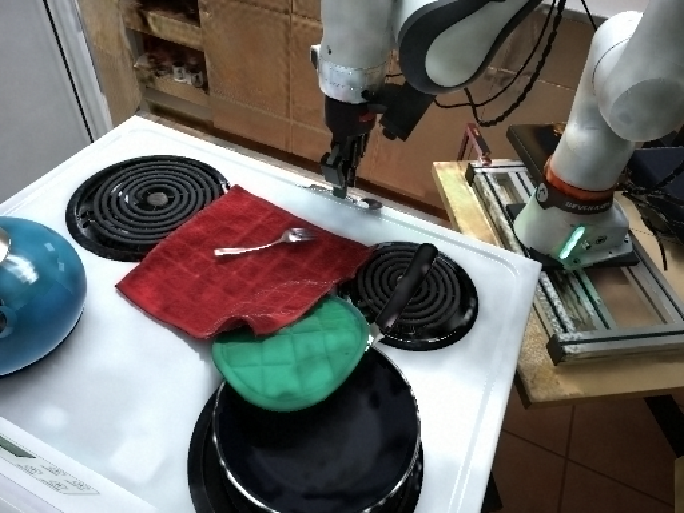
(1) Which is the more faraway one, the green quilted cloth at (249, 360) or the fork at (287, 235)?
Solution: The fork.
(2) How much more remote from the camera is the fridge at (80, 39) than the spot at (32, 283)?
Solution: Approx. 0.484 meters.
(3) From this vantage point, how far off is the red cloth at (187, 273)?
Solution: Approx. 0.665 meters.
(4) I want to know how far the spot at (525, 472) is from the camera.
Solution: Approx. 1.437 meters.
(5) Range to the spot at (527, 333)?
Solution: Approx. 0.862 meters.
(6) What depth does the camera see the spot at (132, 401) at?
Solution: Approx. 0.544 meters.
